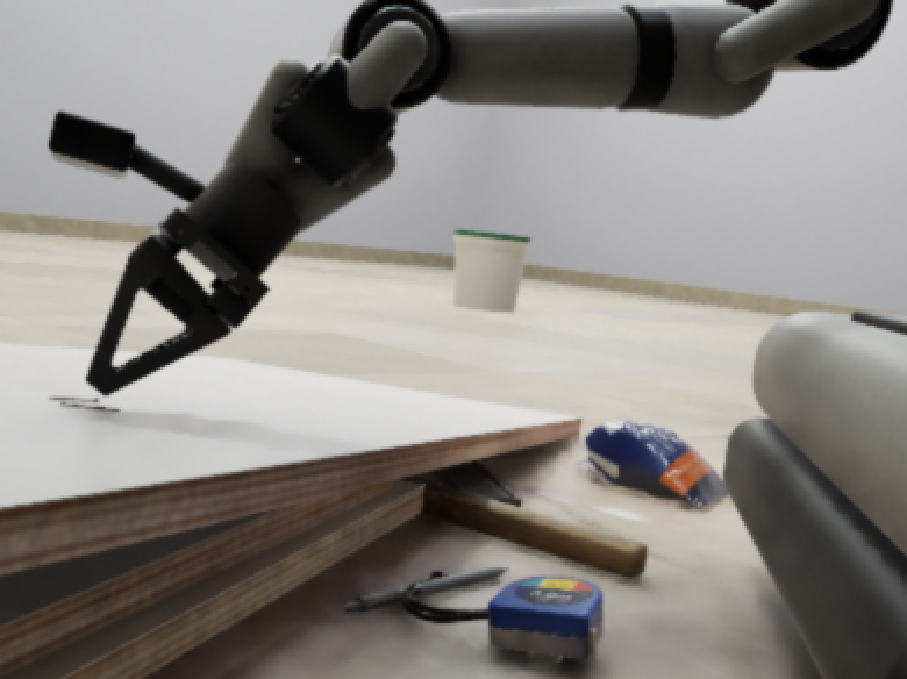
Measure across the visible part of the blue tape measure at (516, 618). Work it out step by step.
Real size ~ 10.7 cm
Endpoints: (414, 615), (604, 622)
Size in pixels = sqrt((604 - 414)**2 + (622 - 615)**2) = 190 px
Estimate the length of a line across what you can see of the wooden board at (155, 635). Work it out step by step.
Real size ~ 2.7 cm
Endpoints: (143, 609), (169, 662)
Size in pixels = sqrt((169 - 143)**2 + (662 - 609)**2) = 59 px
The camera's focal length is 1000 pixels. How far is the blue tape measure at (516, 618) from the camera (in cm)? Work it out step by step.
Distance = focal length * real size / size in pixels = 1000 * 10.7 / 190 = 56.3 cm
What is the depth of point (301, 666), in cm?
51.3
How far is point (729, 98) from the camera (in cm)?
63.1
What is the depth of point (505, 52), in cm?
58.5
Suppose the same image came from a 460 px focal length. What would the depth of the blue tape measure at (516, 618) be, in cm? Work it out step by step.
Distance = focal length * real size / size in pixels = 460 * 10.7 / 190 = 25.9 cm
